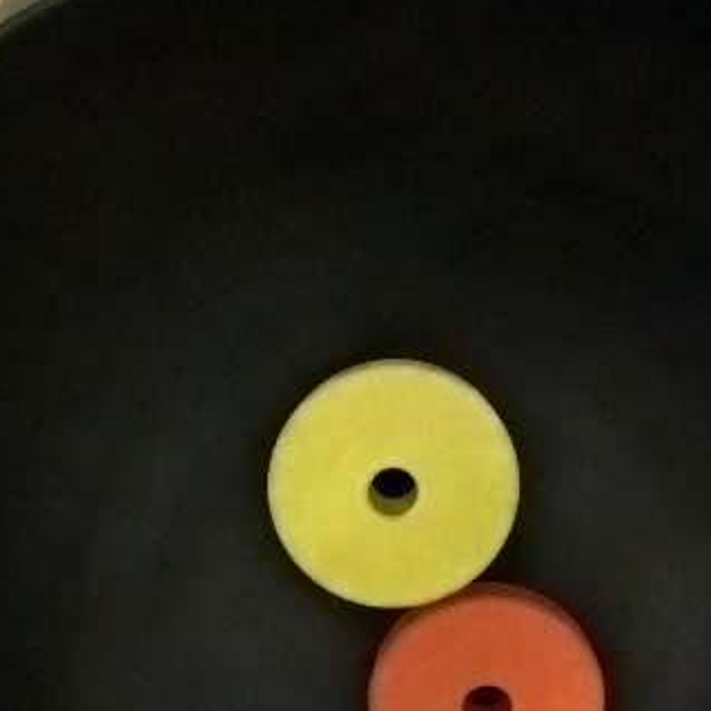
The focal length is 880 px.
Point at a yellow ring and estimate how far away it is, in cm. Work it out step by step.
Pixel: (355, 424)
Edges: (305, 573), (482, 396)
Size in pixels = √((482 - 305)² + (573 - 396)²) = 250 px
Real size ≈ 3.7 cm
Distance from the camera = focal length · real size / size in pixels = 880 · 3.7 / 250 = 13.0 cm
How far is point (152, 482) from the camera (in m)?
0.14
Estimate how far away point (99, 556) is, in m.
0.13
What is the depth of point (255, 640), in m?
0.14
